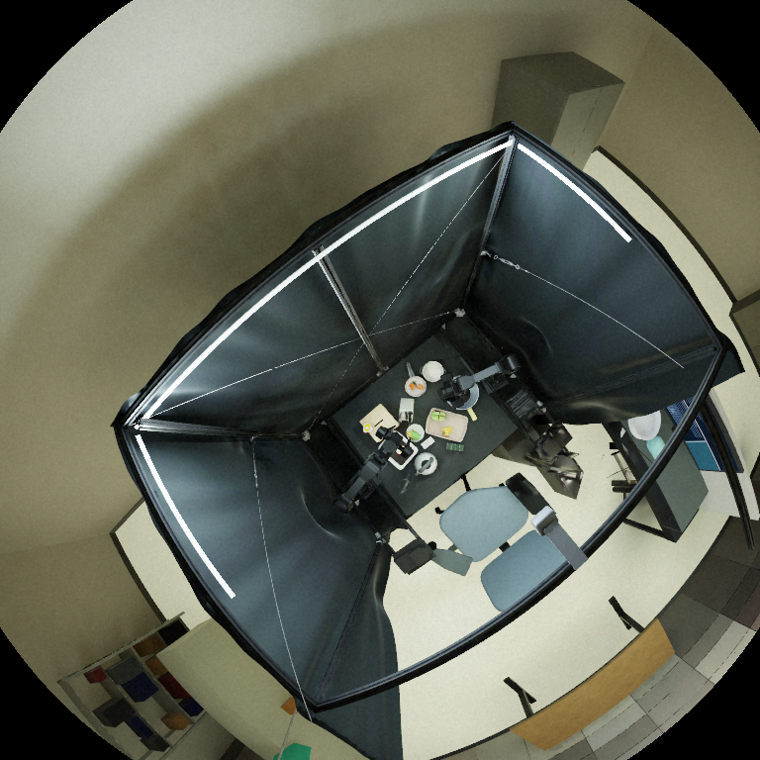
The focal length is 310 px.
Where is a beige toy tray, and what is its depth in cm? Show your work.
Location: (459, 426)
Edges: (426, 419), (466, 430)
Size in the image = √((466 − 426)² + (430 − 419)²) = 41 px
Real size ≈ 23.1 cm
Distance from the camera = focal length × real size / size in the image = 310 × 23.1 / 41 = 174.7 cm
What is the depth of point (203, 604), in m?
0.447
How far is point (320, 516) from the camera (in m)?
1.429
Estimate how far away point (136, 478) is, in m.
0.503
